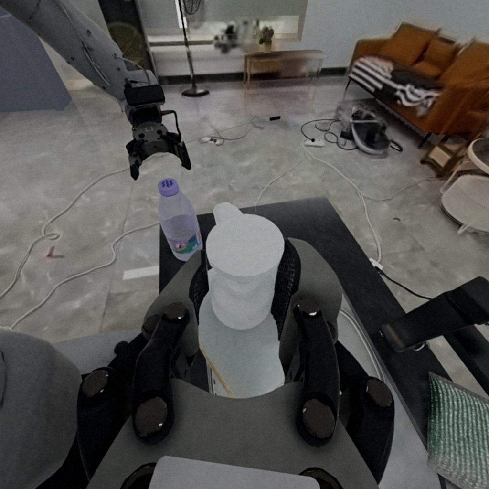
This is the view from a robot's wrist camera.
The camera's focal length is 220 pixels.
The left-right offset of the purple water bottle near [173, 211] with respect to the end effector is 5.0 in left.
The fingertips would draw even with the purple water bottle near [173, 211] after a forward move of 9.0 in.
